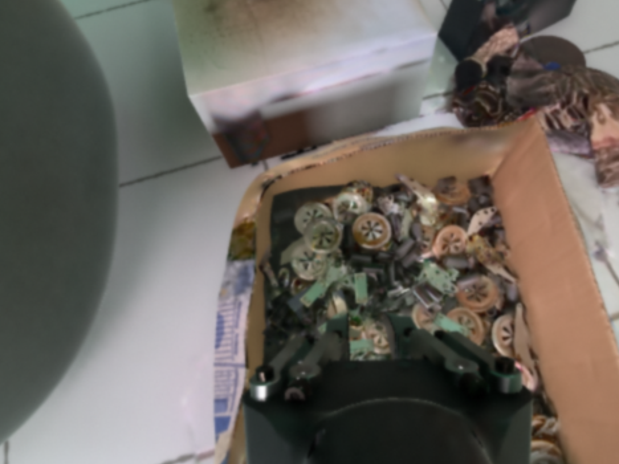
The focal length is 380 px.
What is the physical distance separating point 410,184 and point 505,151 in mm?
92

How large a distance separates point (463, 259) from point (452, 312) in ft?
0.176

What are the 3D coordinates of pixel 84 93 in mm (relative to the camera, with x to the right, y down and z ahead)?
(-196, -122, 356)

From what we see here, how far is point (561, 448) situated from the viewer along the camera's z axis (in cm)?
27.6

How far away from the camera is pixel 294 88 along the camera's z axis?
364 millimetres

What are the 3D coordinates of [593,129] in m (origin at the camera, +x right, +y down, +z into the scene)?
(0.304, -0.109, 0.385)

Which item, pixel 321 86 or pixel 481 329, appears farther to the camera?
pixel 321 86

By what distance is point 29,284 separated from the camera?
26.5 centimetres

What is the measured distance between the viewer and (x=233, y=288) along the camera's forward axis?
0.294 metres

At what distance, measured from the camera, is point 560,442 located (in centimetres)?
27.8

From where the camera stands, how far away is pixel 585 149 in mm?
398

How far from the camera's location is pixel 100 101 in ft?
1.258

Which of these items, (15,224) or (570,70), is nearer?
(15,224)

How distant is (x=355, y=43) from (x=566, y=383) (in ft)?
1.105

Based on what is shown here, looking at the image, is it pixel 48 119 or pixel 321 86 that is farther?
pixel 321 86

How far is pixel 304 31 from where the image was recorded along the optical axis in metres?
0.365

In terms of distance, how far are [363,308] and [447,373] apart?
0.249 meters

